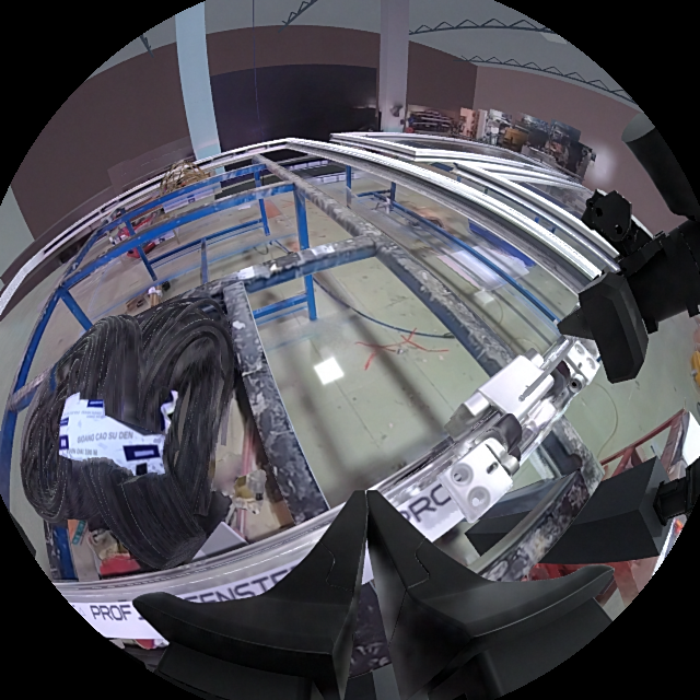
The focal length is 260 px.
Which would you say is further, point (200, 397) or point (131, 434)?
point (200, 397)

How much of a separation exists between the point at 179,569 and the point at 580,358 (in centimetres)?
48.2

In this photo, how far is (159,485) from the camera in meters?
0.187

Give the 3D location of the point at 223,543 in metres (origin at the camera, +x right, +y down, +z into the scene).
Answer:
(-0.160, 0.245, 0.240)

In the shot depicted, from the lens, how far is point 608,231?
0.098m

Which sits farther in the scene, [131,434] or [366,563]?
[131,434]

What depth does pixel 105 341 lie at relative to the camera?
0.226m

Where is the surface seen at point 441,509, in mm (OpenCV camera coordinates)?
(70, 123, 167)

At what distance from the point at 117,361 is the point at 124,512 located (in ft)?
0.525

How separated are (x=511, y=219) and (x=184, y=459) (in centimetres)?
86.8

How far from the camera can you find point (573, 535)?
0.994ft

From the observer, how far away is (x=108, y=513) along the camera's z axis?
0.436 ft

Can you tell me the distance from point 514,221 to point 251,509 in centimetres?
83.8

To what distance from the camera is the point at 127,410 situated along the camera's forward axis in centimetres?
19.2

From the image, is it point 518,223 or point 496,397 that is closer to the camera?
point 496,397

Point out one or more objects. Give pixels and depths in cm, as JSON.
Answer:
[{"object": "red rack", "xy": [616, 456], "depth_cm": 64.4}]

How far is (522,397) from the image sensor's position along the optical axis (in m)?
0.159

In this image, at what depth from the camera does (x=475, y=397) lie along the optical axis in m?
0.189
